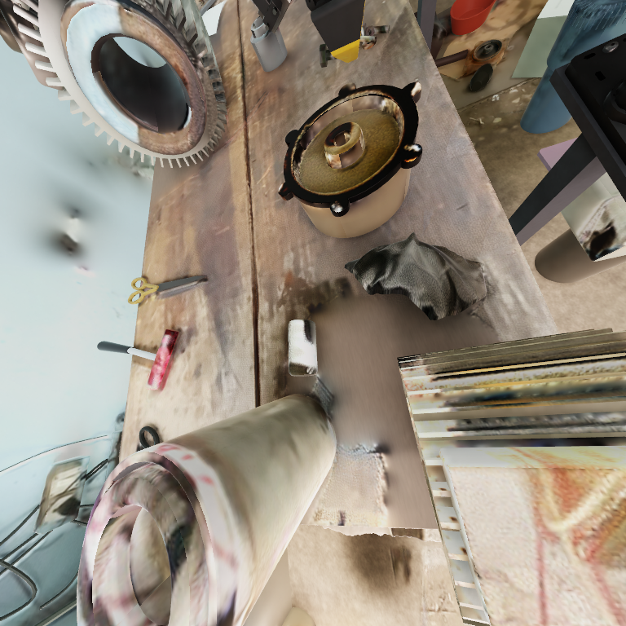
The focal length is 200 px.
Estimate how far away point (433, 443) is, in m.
0.13
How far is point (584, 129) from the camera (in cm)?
25.6
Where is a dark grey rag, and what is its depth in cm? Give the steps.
Position in the image: (439, 270)
Opposite edges: (366, 253), (479, 300)
Apparent size = sqrt((479 - 366)^2 + (300 - 253)^2) = 122 px
Physical size ≈ 14.9 cm
Depth = focal length * physical size / apparent size = 200 * 14.9 / 122 = 24.4 cm
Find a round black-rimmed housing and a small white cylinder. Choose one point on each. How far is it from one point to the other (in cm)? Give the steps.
Round black-rimmed housing: pixel (375, 140), depth ≈ 27.5 cm
Small white cylinder: pixel (306, 338), depth ≈ 29.7 cm
Gap in the image plane ≈ 28.7 cm
Depth gap = 29.7 - 27.5 = 2.2 cm
Distance = sqrt(gap in the image plane^2 + depth gap^2) = sqrt(28.7^2 + 2.2^2) = 28.8 cm
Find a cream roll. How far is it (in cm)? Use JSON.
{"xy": [200, 540], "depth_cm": 10.7}
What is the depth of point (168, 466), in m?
0.12
